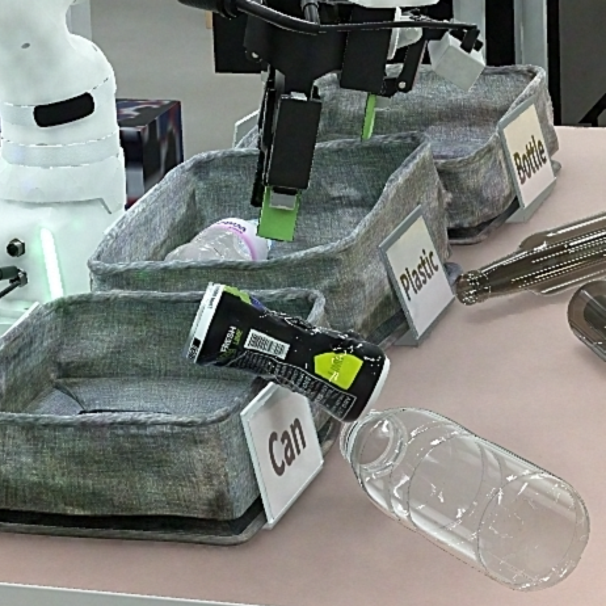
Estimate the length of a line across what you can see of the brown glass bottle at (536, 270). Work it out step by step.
Physical size ≈ 4.8 cm
Endpoints: (526, 238), (544, 296)
Size in pixels = √((544 − 526)² + (296 − 238)²) = 61 px
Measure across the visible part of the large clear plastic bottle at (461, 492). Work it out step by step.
Physical size ≈ 7.5 cm
Endpoints: (434, 544), (489, 442)
Size in pixels = √((489 − 434)² + (544 − 442)²) = 116 px
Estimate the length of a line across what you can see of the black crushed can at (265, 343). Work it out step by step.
Physical size ≈ 13.4 cm
Endpoints: (195, 316), (380, 389)
Size in pixels = √((380 − 195)² + (389 − 316)²) = 199 px
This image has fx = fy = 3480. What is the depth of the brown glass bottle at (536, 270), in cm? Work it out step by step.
Depth = focal length × physical size ÷ size in pixels = 3480 × 4.8 ÷ 61 = 273.8 cm
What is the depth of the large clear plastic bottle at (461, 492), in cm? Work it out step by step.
Depth = focal length × physical size ÷ size in pixels = 3480 × 7.5 ÷ 116 = 225.0 cm
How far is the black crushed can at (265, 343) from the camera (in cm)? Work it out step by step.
Depth = focal length × physical size ÷ size in pixels = 3480 × 13.4 ÷ 199 = 234.3 cm
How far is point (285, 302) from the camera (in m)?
2.54
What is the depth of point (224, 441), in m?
2.29
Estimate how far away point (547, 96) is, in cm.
314.7
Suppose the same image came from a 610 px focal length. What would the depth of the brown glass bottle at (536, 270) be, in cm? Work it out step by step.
Depth = focal length × physical size ÷ size in pixels = 610 × 4.8 ÷ 61 = 48.0 cm
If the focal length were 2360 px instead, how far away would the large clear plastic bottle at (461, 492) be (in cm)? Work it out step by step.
Depth = focal length × physical size ÷ size in pixels = 2360 × 7.5 ÷ 116 = 152.6 cm
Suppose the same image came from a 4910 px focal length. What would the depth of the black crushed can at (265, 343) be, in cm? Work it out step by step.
Depth = focal length × physical size ÷ size in pixels = 4910 × 13.4 ÷ 199 = 330.6 cm
